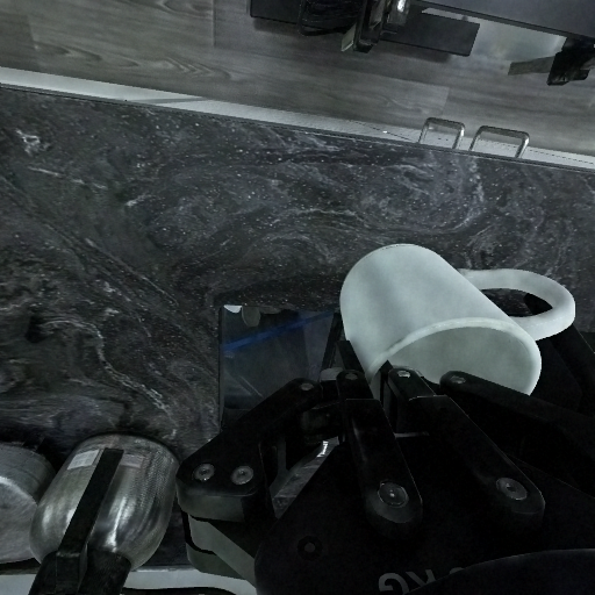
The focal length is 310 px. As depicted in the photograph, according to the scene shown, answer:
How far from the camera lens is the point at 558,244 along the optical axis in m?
0.33

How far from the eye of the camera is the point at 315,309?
35.6cm

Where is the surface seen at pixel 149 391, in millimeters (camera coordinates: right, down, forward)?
(-194, 123, 410)

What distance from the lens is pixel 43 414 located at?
42.2cm

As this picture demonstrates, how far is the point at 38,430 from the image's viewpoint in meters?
0.44

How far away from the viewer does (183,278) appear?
0.32 m

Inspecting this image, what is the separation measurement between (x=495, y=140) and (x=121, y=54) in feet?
3.94

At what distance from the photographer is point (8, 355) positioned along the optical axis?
0.36m

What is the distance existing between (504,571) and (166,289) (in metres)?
0.34

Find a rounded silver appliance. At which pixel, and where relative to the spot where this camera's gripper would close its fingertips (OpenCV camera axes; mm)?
[116, 508], offset (-246, 219, 204)

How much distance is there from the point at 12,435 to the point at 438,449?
1.854 feet

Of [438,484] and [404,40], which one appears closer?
[438,484]

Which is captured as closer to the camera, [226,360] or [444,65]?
[226,360]

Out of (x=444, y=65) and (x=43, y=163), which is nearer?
(x=43, y=163)

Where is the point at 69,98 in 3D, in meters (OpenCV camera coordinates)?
(-0.172, -0.151, 0.237)

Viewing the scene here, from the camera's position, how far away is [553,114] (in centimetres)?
103.9

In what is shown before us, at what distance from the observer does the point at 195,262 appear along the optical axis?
31.5cm

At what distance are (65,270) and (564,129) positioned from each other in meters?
1.47
